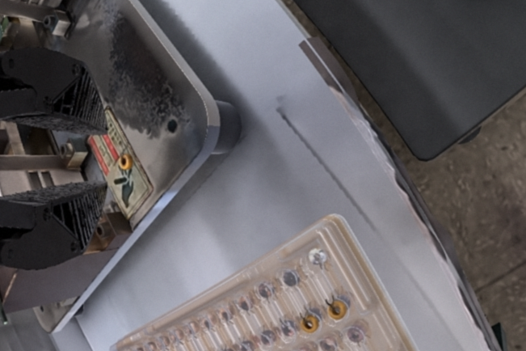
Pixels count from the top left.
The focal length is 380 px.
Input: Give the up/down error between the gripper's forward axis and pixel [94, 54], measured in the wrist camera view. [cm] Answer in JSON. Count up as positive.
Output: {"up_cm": 7.5}
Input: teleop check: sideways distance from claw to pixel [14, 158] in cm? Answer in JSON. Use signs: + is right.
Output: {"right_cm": -7.8}
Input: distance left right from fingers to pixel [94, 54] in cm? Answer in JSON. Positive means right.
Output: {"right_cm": -3.5}
